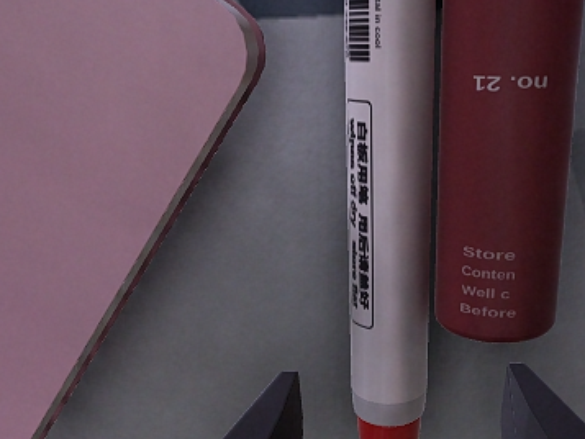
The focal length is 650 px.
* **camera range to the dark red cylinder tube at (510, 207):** 10.3 centimeters
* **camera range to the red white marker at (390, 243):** 11.3 centimeters
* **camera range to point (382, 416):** 12.3 centimeters
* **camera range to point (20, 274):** 11.2 centimeters
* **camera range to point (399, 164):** 11.0 centimeters
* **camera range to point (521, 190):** 10.2 centimeters
